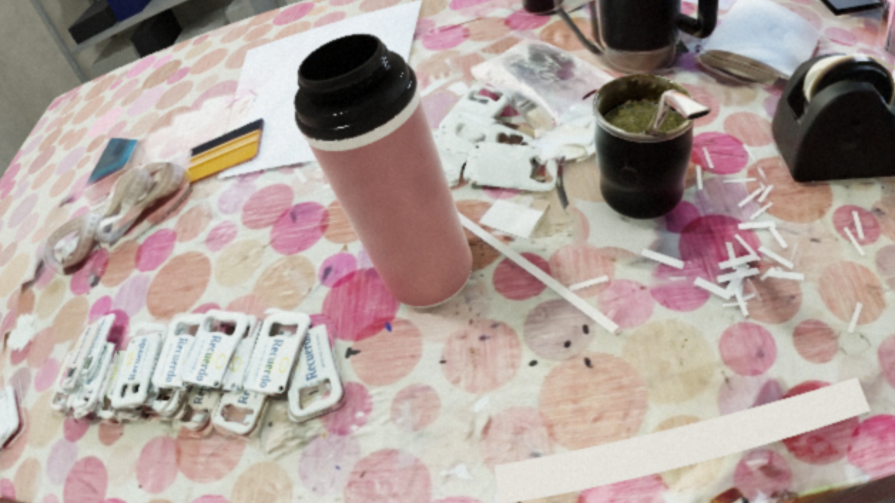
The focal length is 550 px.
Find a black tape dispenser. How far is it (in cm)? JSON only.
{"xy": [865, 123], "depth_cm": 38.5}
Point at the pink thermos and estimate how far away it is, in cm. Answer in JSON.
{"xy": [375, 126], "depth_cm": 28.7}
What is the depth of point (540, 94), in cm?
53.2
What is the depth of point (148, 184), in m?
0.566
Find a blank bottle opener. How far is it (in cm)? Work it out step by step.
Pixel: (498, 168)
Opposite edges: (467, 161), (556, 171)
Apparent size = √((556 − 467)² + (171 − 161)²) = 90 px
Physical size ≈ 8.3 cm
Depth = focal length × physical size / apparent size = 550 × 8.3 / 90 = 50.7 cm
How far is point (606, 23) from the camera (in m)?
0.543
